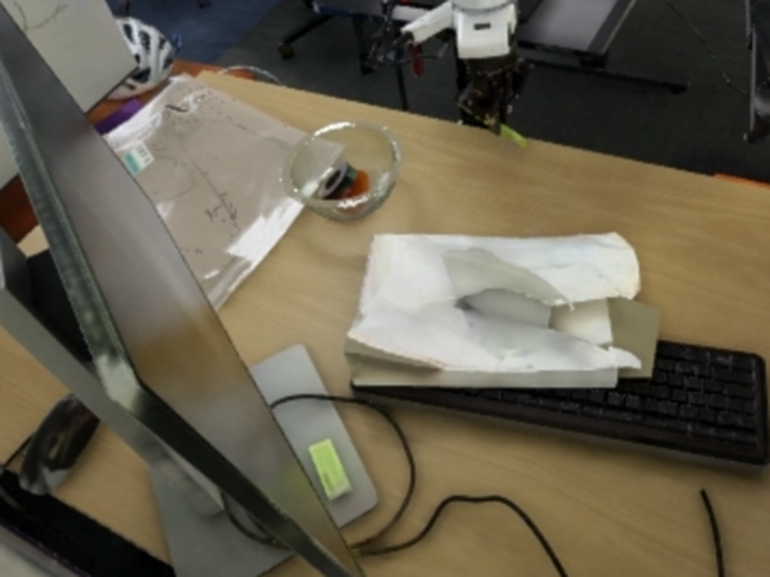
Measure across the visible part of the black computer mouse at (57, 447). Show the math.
Real size ≈ 5.9 cm
Opposite edges: (34, 432), (76, 460)
Apparent size = √((76 - 34)² + (460 - 432)²) = 50 px
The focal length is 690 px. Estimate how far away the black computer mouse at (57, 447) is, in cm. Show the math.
Depth = focal length · real size / apparent size = 690 · 5.9 / 50 = 81.4 cm
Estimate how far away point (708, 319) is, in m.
0.823
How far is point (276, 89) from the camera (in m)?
1.249
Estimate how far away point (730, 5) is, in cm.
245.4
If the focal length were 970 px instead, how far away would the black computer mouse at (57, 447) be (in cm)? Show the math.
Depth = focal length · real size / apparent size = 970 · 5.9 / 50 = 114.5 cm
